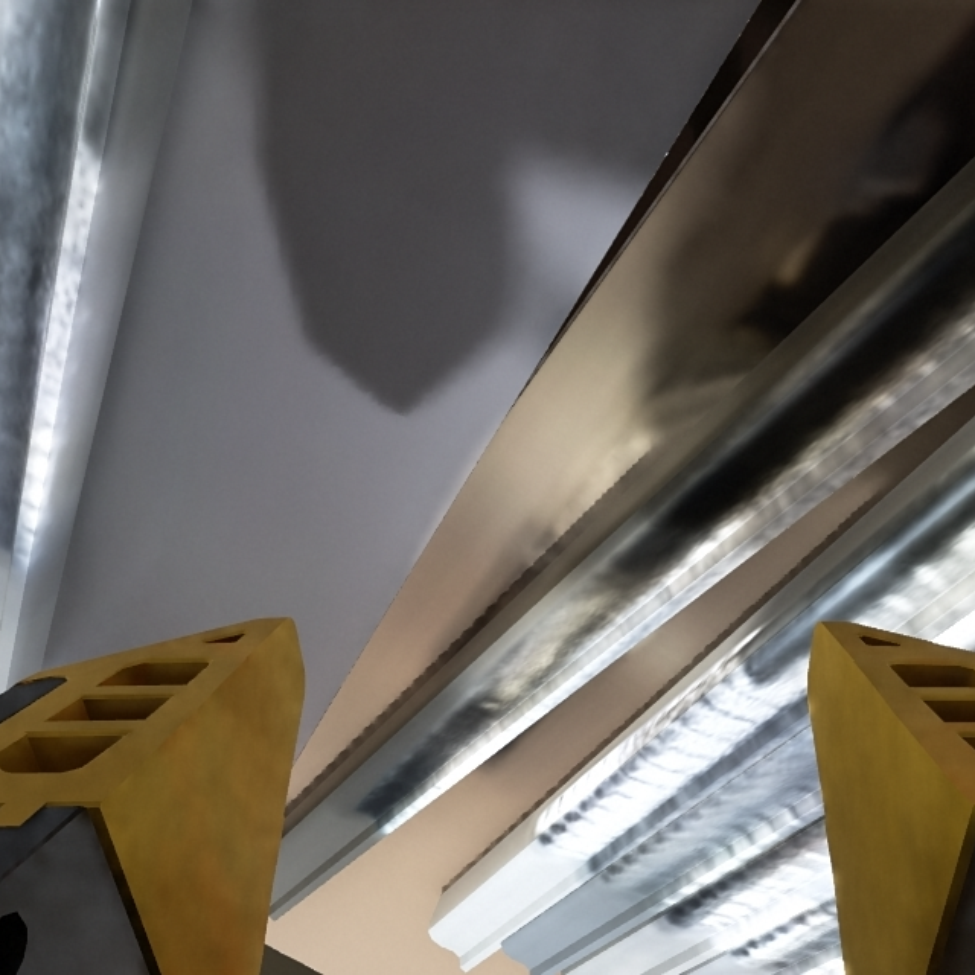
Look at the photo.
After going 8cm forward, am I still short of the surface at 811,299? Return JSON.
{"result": false}
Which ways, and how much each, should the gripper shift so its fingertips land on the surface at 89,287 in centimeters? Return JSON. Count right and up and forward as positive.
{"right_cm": -7.6, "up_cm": 4.8, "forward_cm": 3.4}
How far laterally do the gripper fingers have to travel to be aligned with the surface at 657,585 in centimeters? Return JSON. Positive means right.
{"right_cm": 2.1}
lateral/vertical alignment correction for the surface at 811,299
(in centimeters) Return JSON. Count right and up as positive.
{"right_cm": 4.5, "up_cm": 4.2}
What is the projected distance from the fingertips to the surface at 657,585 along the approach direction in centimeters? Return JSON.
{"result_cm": 5.5}
